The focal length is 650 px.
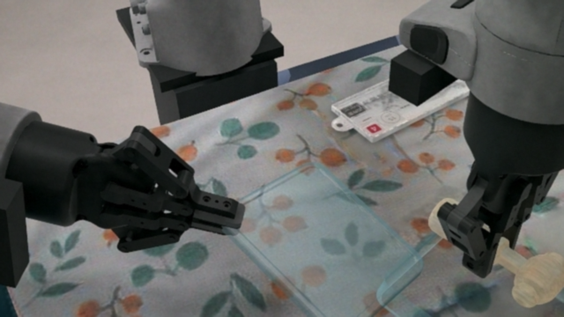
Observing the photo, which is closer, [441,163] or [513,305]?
[513,305]

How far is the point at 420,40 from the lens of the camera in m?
0.41

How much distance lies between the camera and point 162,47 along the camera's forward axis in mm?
806

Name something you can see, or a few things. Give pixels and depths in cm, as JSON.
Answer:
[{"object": "beige wooden toy", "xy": [534, 271], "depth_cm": 46.6}]

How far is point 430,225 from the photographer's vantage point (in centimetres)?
52.2

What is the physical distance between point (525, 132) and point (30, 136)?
341mm

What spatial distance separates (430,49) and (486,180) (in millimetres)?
91

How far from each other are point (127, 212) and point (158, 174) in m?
0.05

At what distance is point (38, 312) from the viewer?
566 mm

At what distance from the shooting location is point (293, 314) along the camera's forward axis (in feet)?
1.82

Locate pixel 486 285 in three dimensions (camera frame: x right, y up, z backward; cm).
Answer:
(18.0, -11.3, -57.1)

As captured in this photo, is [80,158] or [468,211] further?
[80,158]

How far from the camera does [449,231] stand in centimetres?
43.7

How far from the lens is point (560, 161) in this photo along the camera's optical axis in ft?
1.29

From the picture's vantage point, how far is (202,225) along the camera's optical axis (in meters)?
0.50

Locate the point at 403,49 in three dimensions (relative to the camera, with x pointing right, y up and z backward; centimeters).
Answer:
(16.0, 14.3, -85.0)

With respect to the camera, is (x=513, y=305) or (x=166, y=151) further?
(x=513, y=305)

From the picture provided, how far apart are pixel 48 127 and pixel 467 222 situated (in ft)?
1.02
